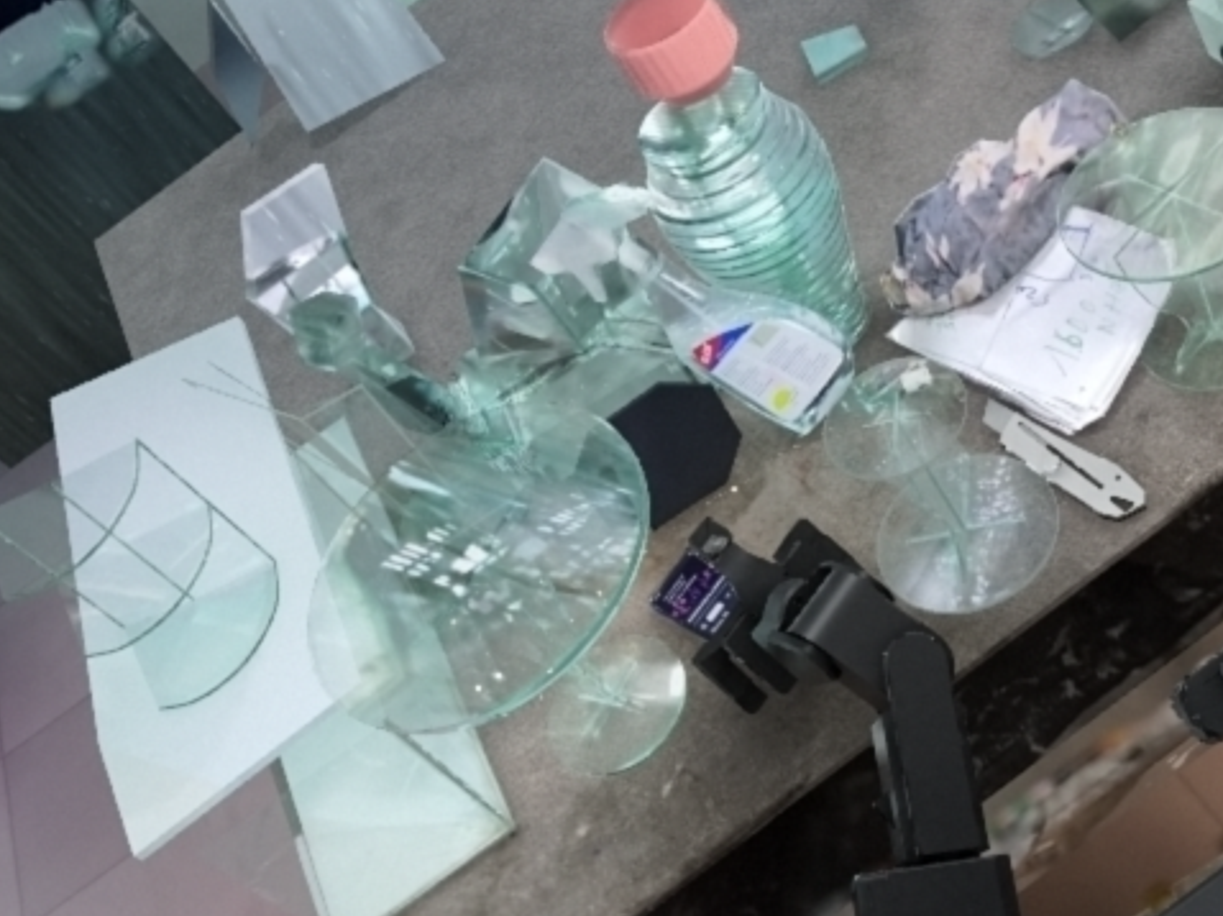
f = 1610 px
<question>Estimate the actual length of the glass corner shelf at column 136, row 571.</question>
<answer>0.21 m</answer>
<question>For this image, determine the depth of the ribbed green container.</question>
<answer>1.34 m</answer>
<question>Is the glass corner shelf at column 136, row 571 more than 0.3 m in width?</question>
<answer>no</answer>
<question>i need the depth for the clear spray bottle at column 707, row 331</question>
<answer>1.36 m</answer>
